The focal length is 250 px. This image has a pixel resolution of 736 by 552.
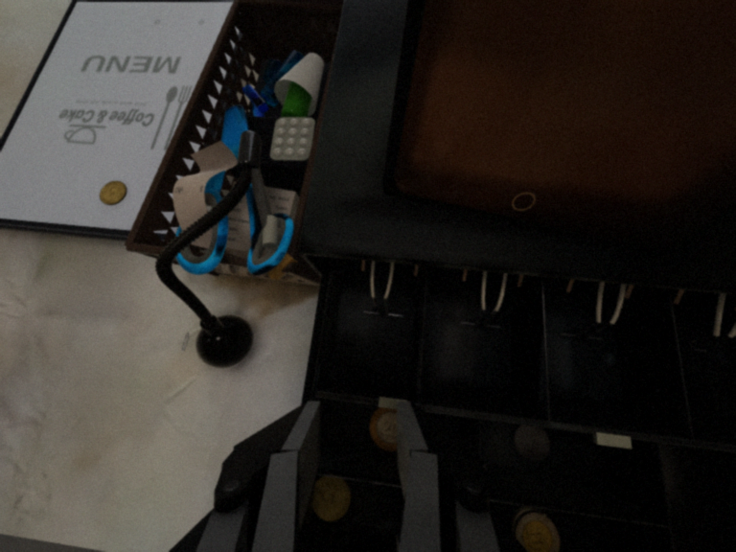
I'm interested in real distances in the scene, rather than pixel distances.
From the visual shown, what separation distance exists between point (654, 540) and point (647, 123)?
0.209 metres

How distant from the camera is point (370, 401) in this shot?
0.147m

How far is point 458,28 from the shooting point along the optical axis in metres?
0.093

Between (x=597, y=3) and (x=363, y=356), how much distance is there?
0.199 m

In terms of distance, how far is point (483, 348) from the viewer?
0.616 ft

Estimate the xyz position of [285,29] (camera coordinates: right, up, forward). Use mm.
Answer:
(-81, 240, 245)

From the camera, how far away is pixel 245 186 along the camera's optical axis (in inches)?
6.54

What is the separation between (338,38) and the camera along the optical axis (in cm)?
18.2

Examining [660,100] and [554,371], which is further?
[554,371]

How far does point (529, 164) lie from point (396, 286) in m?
0.115

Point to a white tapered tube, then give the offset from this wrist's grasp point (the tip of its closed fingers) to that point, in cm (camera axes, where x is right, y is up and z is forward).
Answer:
(310,67), offset (-4.9, 26.2, 11.2)

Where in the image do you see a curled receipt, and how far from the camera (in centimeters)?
(195, 206), 17.0 centimeters

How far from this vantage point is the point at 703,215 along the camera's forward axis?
0.118 meters

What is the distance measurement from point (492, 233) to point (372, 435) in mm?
152

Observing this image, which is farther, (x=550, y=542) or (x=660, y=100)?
(x=550, y=542)

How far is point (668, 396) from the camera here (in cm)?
15.0

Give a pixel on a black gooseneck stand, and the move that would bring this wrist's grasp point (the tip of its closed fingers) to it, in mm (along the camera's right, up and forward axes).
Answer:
(230, 341), offset (-107, 19, 87)

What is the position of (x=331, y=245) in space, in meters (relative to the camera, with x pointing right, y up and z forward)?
(-0.021, 0.017, 0.146)

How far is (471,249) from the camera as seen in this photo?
0.143 meters

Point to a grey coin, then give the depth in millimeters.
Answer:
[528, 443], 170 millimeters

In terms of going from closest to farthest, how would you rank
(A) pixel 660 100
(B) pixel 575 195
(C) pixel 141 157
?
(A) pixel 660 100 → (B) pixel 575 195 → (C) pixel 141 157

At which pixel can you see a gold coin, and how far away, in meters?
(332,506), 0.166 meters
